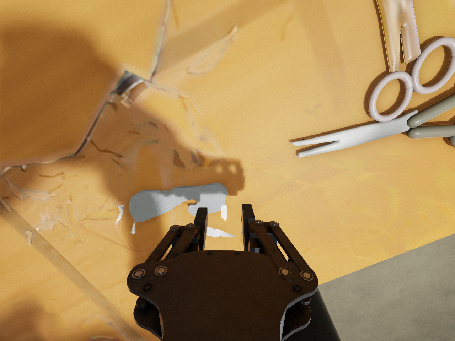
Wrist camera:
The gripper, to aim squarely at the scissors at pixel (347, 137), must move in the image up.
To bring the fingertips to the long slender scissors at pixel (406, 26), the gripper must move twelve centimetres right, thirteen centimetres up and three centimetres forward.
Getting the TCP in line with point (411, 12) takes twelve centimetres right and fourteen centimetres up.
The gap between the jaw tips and point (444, 74) is about nineteen centimetres.
Depth aside, aligning with point (384, 11) needs a move of eleven centimetres right and fourteen centimetres up.
The side-to-side move that centers the gripper on the scissors at pixel (347, 137) is ten centimetres right.
Ignoring sideways offset, point (384, 11) is ahead of the fingertips along the gripper's pointing direction by three centimetres.
